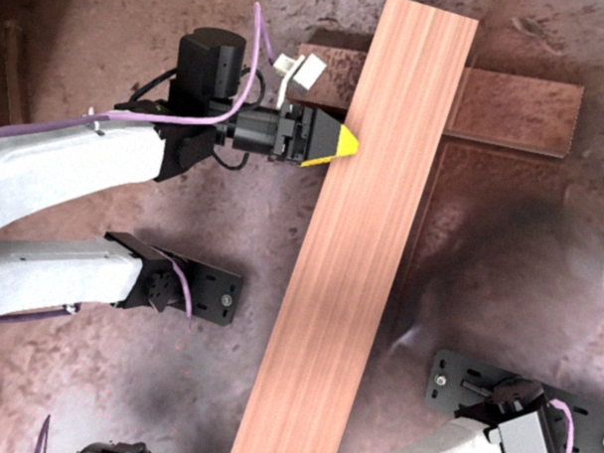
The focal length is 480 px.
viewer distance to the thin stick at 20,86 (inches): 31
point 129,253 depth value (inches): 21
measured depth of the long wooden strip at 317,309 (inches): 22
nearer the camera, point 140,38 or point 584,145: point 584,145
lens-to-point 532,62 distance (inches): 23
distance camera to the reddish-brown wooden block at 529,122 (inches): 22
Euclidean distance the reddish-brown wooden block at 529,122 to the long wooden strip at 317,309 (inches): 13
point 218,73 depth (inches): 19
